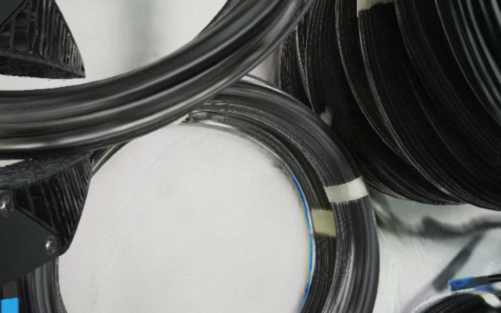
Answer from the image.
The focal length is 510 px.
**What's the distance between the gripper's fingertips and the ring at (411, 112)?**
19.7 cm.

